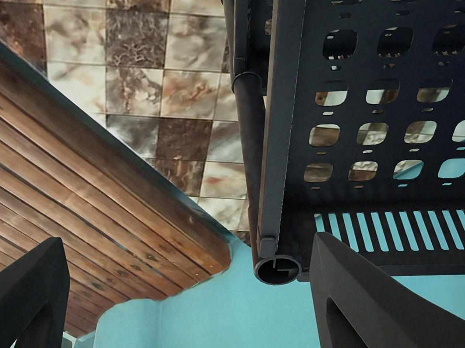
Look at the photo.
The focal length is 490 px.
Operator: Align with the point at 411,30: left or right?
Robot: right
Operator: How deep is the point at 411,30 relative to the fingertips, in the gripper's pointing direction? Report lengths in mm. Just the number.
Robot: 250
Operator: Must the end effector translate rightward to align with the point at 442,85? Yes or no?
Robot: yes
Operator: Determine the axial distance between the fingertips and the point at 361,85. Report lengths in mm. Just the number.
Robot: 92
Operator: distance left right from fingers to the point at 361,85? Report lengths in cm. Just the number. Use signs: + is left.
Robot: -6.6
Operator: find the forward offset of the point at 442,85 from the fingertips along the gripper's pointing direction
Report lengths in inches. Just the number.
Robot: 8.7
